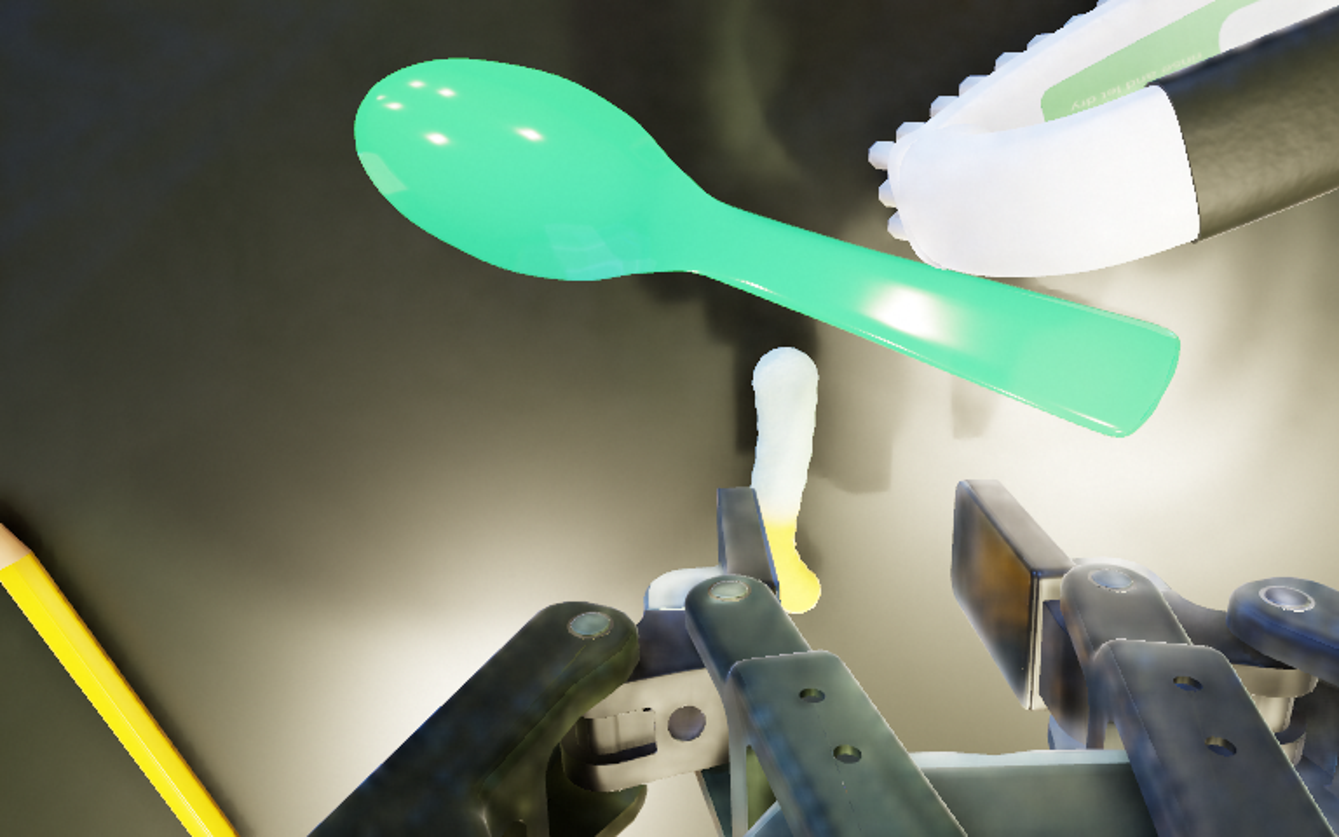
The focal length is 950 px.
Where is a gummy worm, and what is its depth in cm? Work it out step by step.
Position in the image: (790, 435)
Edge pixels: (751, 481), (805, 480)
Apparent size = sqrt((805 - 751)**2 + (481 - 480)**2) = 54 px
Physical size ~ 1.0 cm
Distance = focal length * physical size / apparent size = 950 * 1.0 / 54 = 17.6 cm
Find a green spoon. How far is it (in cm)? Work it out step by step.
Position in the image: (482, 122)
Edge pixels: (361, 104), (1148, 419)
Apparent size = sqrt((1148 - 361)**2 + (419 - 104)**2) = 848 px
Physical size ~ 15.5 cm
Distance = focal length * physical size / apparent size = 950 * 15.5 / 848 = 17.4 cm
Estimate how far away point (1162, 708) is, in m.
0.089
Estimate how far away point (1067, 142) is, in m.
0.113
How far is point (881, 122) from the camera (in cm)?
17.0
